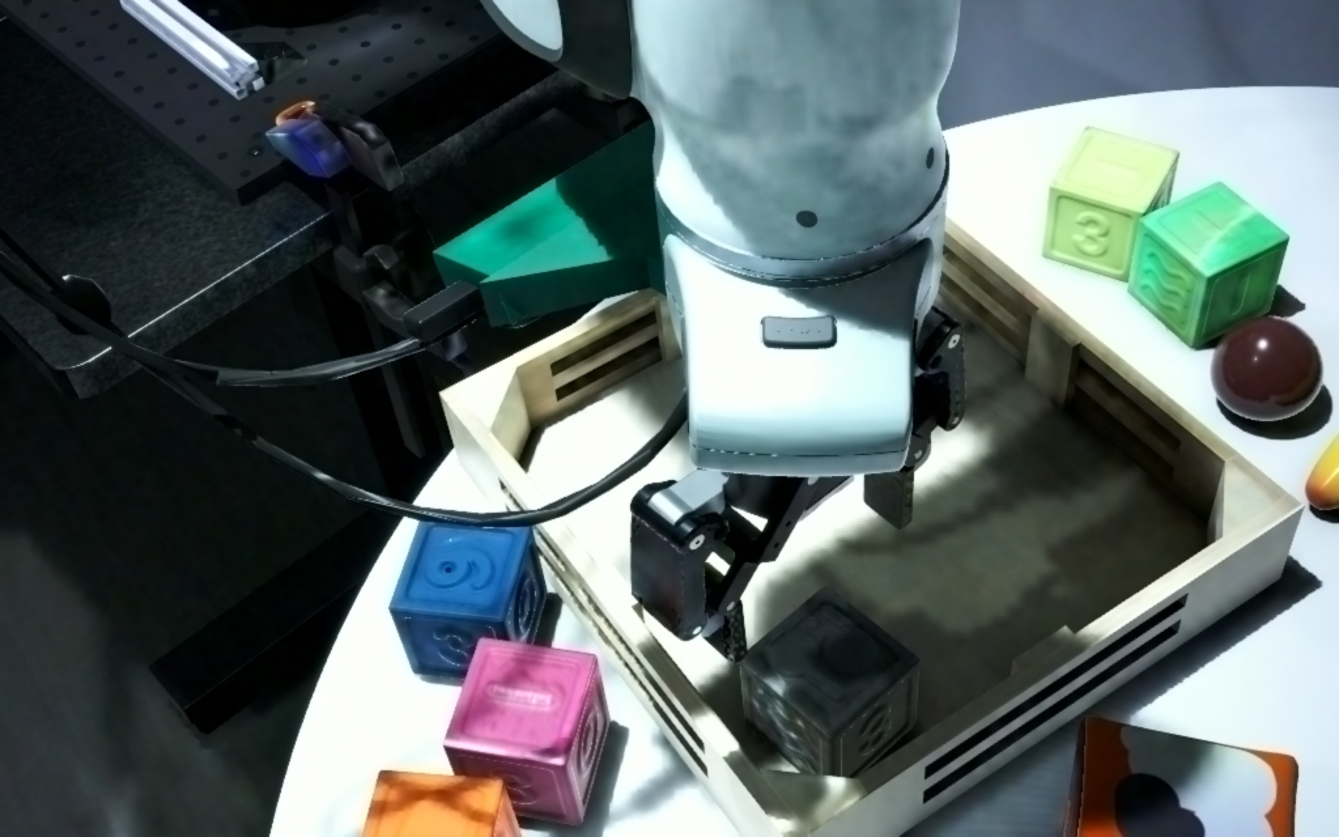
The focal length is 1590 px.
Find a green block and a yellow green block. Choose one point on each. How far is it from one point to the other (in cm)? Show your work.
Green block: at (1206, 258), depth ≈ 80.3 cm
Yellow green block: at (1092, 185), depth ≈ 84.6 cm
Difference across the image ≈ 6.3 cm
Depth difference = 84.6 − 80.3 = 4.3 cm
Straight-line distance = √(difference across the image² + depth difference²) = √(6.3² + 4.3²) = 7.6 cm
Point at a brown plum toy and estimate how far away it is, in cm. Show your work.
Pixel: (1255, 369)
Edge pixels: (1228, 407), (1305, 330)
Size in the image = √((1305 − 1228)² + (407 − 330)²) = 109 px
True size ≈ 5.2 cm
Depth = focal length × true size ÷ size in the image = 1590 × 5.2 ÷ 109 = 75.9 cm
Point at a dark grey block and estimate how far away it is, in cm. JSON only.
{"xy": [820, 702], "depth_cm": 64.6}
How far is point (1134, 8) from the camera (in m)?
1.645
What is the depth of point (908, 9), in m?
0.390
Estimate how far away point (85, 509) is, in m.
1.786
